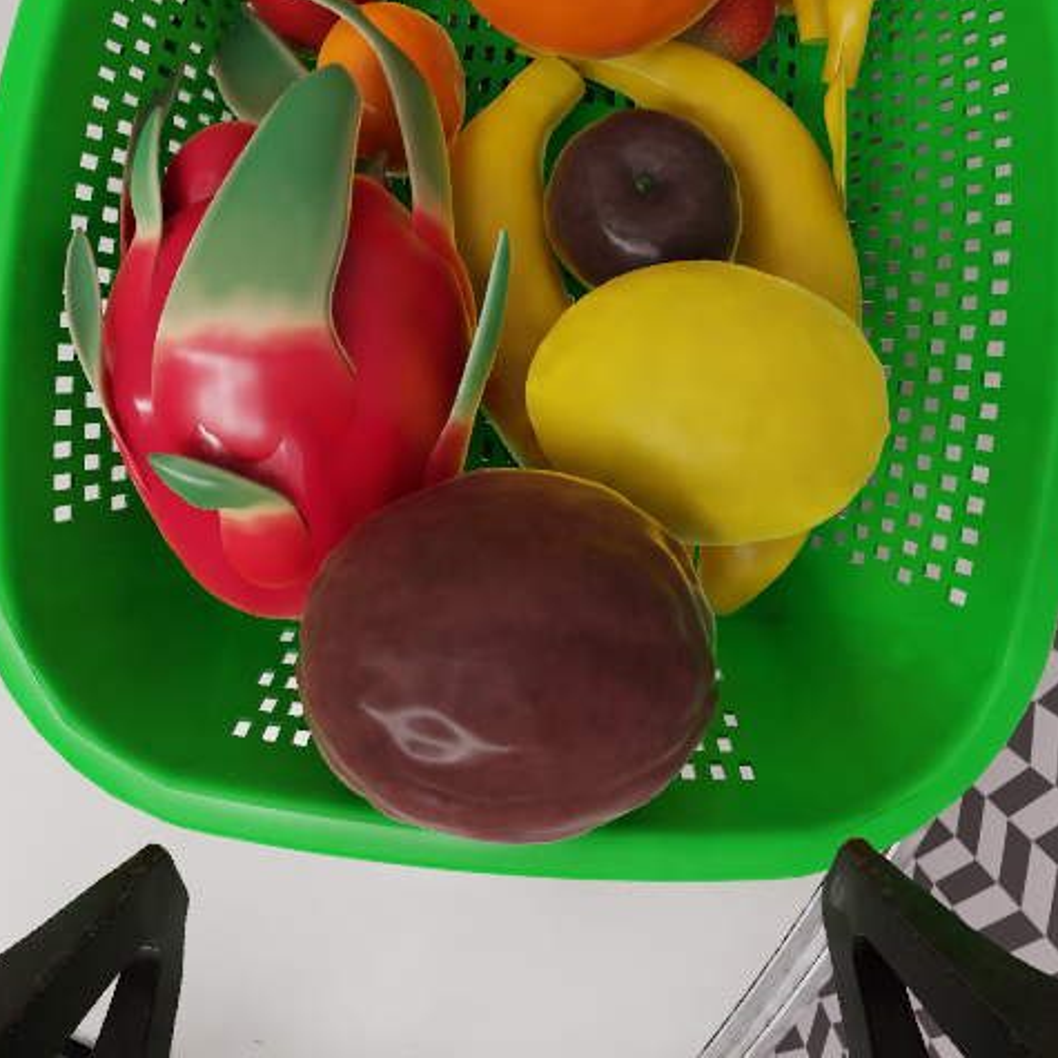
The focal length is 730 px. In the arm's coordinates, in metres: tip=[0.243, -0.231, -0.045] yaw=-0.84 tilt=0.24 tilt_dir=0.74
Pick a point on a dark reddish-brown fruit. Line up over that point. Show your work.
Dark reddish-brown fruit: at (484, 609)
Spot straight below the gripper: (506, 805)
Error right in the image: about -0.003 m
Error up in the image: about 0.035 m
Image right, in the arm's axes = (cos(yaw), sin(yaw)) = (cos(-0.84), sin(-0.84)) = (0.667, -0.745)
Image up, in the arm's axes = (-sin(yaw), cos(yaw)) = (0.745, 0.667)
Move = error right * image right + error up * image up = -0.003 * (0.667, -0.745) + 0.035 * (0.745, 0.667) = (0.024, 0.026) m
Goal = tip + move = (0.243, -0.231) + (0.024, 0.026) = (0.267, -0.205) m
Distance to move = sqrt(0.024^2 + 0.026^2) = 0.035 m
Lined up before moving (within 0.02 m)? 0.035 >= 0.02, so no
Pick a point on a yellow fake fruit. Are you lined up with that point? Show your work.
Yellow fake fruit: at (680, 404)
Spot straight below the gripper: (506, 805)
Error right in the image: about 0.032 m
Error up in the image: about 0.065 m
Image right, in the arm's axes = (cos(yaw), sin(yaw)) = (cos(-0.84), sin(-0.84)) = (0.667, -0.745)
Image up, in the arm's axes = (-sin(yaw), cos(yaw)) = (0.745, 0.667)
Move = error right * image right + error up * image up = 0.032 * (0.667, -0.745) + 0.065 * (0.745, 0.667) = (0.070, 0.020) m
Goal = tip + move = (0.243, -0.231) + (0.070, 0.020) = (0.313, -0.211) m
Distance to move = sqrt(0.070^2 + 0.020^2) = 0.073 m
Lined up (within 0.02 m)? 0.073 >= 0.02, so no
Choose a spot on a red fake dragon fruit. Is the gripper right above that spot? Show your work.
Red fake dragon fruit: at (348, 306)
Spot straight below the gripper: (506, 805)
Error right in the image: about -0.031 m
Error up in the image: about 0.084 m
Image right, in the arm's axes = (cos(yaw), sin(yaw)) = (cos(-0.84), sin(-0.84)) = (0.667, -0.745)
Image up, in the arm's axes = (-sin(yaw), cos(yaw)) = (0.745, 0.667)
Move = error right * image right + error up * image up = -0.031 * (0.667, -0.745) + 0.084 * (0.745, 0.667) = (0.042, 0.079) m
Goal = tip + move = (0.243, -0.231) + (0.042, 0.079) = (0.285, -0.152) m
Distance to move = sqrt(0.042^2 + 0.079^2) = 0.089 m
Lined up (within 0.02 m)? 0.089 >= 0.02, so no
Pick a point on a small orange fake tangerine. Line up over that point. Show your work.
Small orange fake tangerine: at (426, 38)
Spot straight below the gripper: (506, 805)
Error right in the image: about -0.024 m
Error up in the image: about 0.162 m
Image right, in the arm's axes = (cos(yaw), sin(yaw)) = (cos(-0.84), sin(-0.84)) = (0.667, -0.745)
Image up, in the arm's axes = (-sin(yaw), cos(yaw)) = (0.745, 0.667)
Move = error right * image right + error up * image up = -0.024 * (0.667, -0.745) + 0.162 * (0.745, 0.667) = (0.105, 0.126) m
Goal = tip + move = (0.243, -0.231) + (0.105, 0.126) = (0.348, -0.105) m
Distance to move = sqrt(0.105^2 + 0.126^2) = 0.164 m
Lined up before moving (within 0.02 m)? 0.164 >= 0.02, so no
